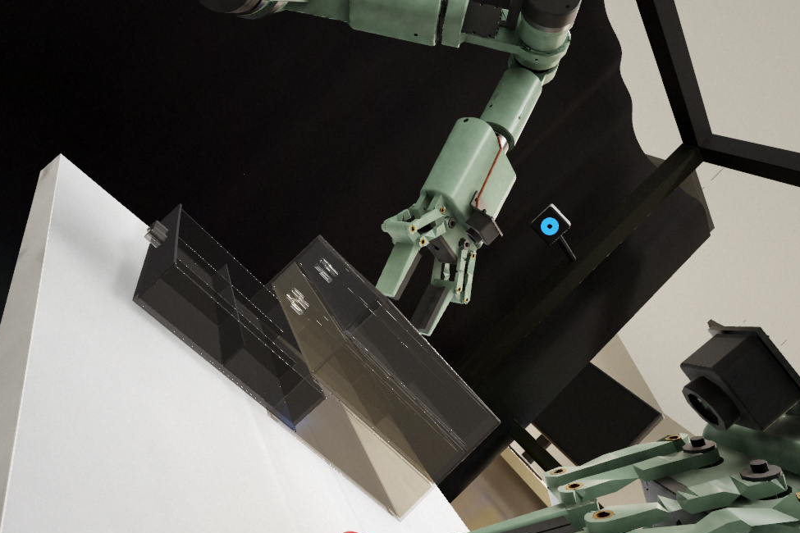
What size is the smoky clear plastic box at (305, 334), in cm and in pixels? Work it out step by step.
Physical size ≈ 27.9 cm
Opposite edges: (165, 216), (458, 464)
Size in pixels = √((458 − 165)² + (464 − 216)²) = 384 px
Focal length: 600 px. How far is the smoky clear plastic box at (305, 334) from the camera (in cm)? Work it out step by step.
Distance = focal length × physical size ÷ size in pixels = 600 × 27.9 ÷ 384 = 43.6 cm
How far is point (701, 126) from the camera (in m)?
1.755
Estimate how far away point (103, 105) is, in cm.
122.8
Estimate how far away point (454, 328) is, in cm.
188.9
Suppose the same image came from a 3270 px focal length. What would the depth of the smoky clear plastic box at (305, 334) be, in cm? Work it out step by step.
Distance = focal length × physical size ÷ size in pixels = 3270 × 27.9 ÷ 384 = 237.6 cm
